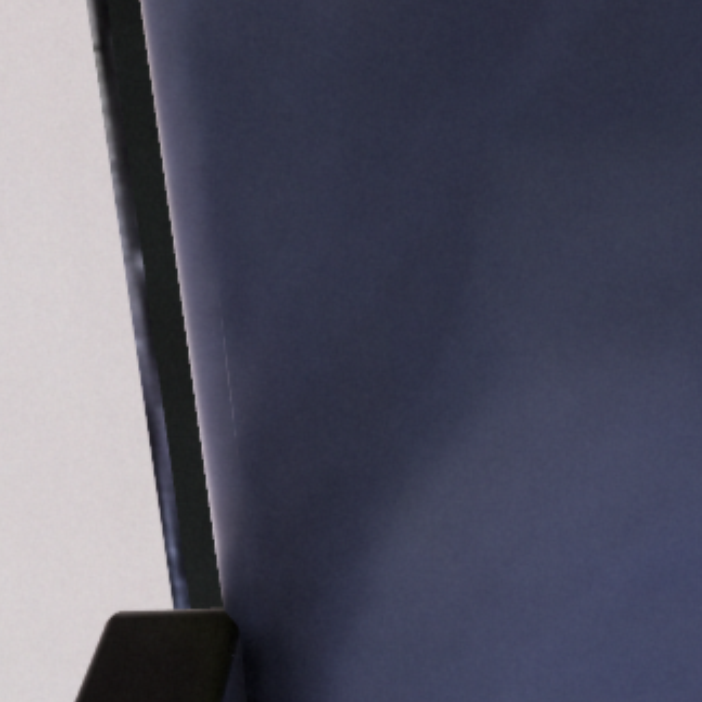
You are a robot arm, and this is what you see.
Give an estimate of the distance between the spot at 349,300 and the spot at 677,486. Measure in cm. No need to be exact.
About 2 centimetres
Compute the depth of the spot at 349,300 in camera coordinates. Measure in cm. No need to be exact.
About 7 centimetres
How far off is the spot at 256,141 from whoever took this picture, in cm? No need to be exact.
About 7 centimetres
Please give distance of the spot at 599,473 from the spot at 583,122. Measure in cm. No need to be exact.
About 2 centimetres
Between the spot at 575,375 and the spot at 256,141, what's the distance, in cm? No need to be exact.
About 2 centimetres
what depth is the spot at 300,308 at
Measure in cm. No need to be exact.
About 7 centimetres
